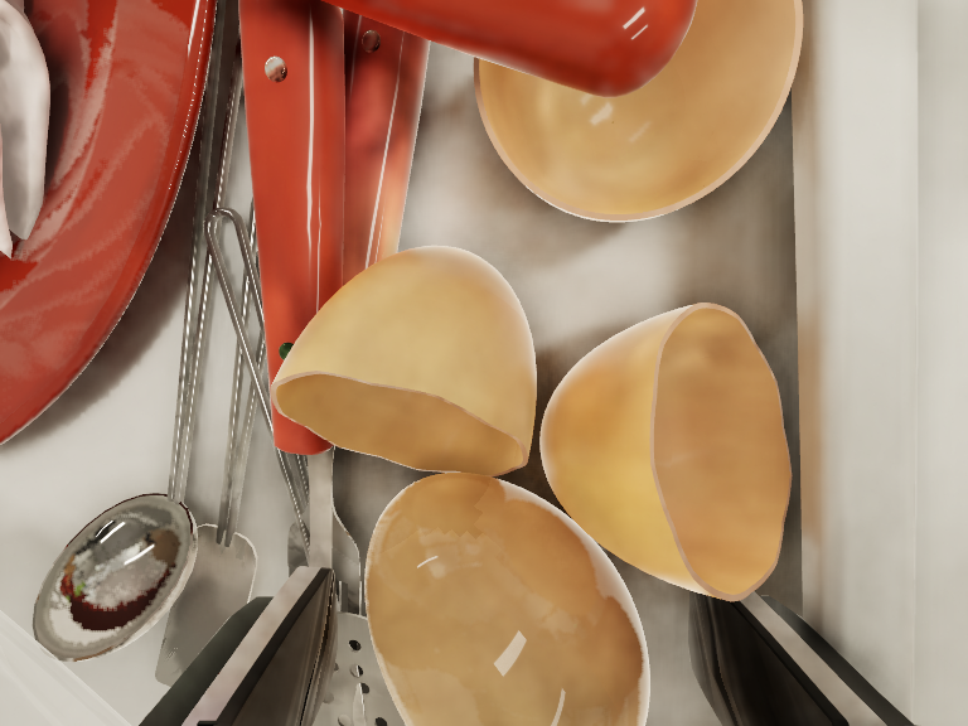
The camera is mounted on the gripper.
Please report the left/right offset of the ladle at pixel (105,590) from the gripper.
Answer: 0.102 m to the left.
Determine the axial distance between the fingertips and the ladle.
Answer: 0.021 m.
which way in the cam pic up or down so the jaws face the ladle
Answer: Down.
